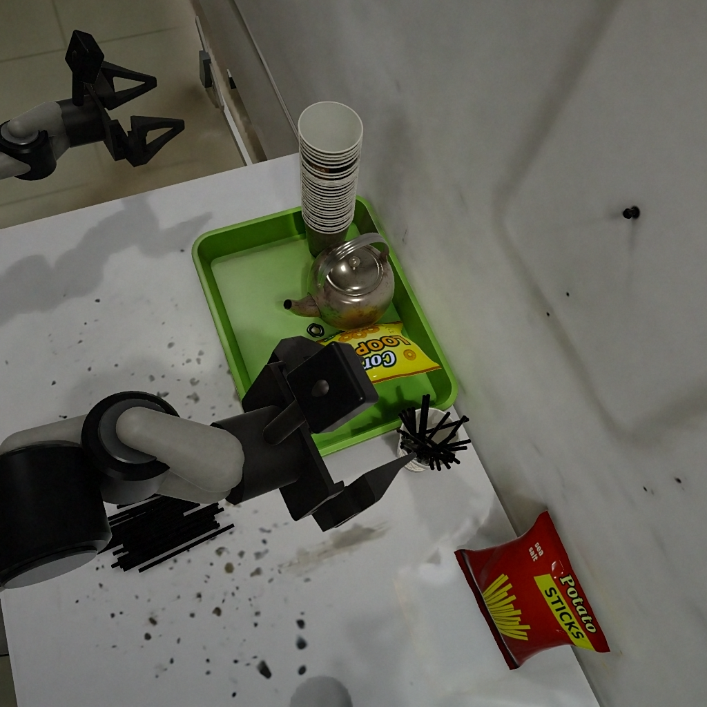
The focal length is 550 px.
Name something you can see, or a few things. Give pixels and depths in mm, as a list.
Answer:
- red snack bag (526, 579): 602 mm
- metal kettle (321, 306): 741 mm

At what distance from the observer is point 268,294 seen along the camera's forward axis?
0.811 meters

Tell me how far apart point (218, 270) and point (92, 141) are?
23.2 cm

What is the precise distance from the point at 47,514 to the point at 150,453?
2.35 inches

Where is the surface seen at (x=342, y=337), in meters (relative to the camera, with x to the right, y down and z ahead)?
(-0.014, -0.021, 0.735)

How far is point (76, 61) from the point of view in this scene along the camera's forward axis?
65.1 centimetres

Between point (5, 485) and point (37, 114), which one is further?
point (37, 114)

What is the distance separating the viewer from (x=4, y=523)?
0.896ft

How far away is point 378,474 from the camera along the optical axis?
384mm

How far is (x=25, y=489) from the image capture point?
281 millimetres

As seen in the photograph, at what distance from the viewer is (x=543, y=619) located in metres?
0.589

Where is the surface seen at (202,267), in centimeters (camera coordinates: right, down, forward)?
(-21.1, -12.0, 77.4)

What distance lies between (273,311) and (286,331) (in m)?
0.038

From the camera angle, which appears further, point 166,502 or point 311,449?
point 166,502

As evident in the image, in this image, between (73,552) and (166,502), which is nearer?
(73,552)

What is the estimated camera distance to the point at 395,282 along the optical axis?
0.806m

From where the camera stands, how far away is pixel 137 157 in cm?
74.0

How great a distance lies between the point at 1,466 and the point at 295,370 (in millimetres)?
160
